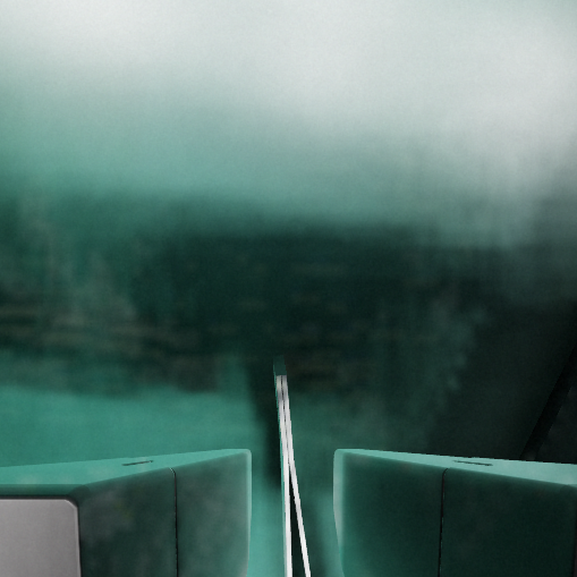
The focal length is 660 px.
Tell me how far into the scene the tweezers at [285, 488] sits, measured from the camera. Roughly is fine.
It's 13 centimetres away.
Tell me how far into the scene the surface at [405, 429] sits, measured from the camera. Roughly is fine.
It's 14 centimetres away.
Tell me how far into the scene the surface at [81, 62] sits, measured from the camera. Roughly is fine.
It's 11 centimetres away.
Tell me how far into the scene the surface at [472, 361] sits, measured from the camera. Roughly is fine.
It's 14 centimetres away.
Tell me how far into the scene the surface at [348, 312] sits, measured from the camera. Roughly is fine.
It's 13 centimetres away.
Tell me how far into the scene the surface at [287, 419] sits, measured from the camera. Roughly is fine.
It's 13 centimetres away.
